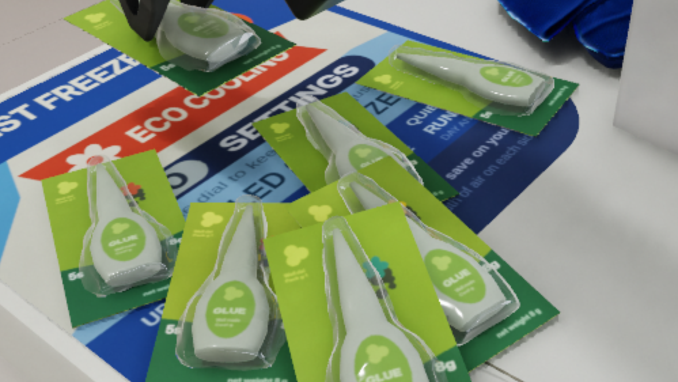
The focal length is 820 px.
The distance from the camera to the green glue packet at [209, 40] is 38.0 cm.
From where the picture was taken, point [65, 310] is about 35.4 cm away.
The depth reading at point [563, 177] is 40.6 cm.
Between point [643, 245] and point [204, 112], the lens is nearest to point [643, 245].
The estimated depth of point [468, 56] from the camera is 50.2 cm.
